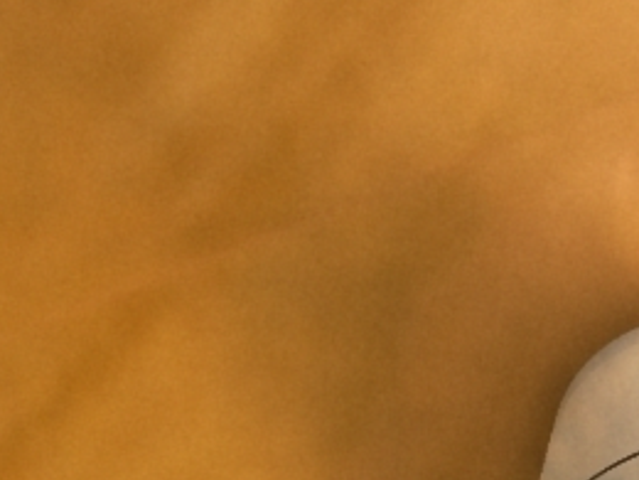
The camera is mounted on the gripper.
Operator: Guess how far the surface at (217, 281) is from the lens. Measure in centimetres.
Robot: ~34.9cm
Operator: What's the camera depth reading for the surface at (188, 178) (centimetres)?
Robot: ~34.4cm
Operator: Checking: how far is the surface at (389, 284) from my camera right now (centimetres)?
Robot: ~34.5cm
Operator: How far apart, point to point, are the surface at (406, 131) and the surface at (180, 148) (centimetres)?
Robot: ~3.9cm
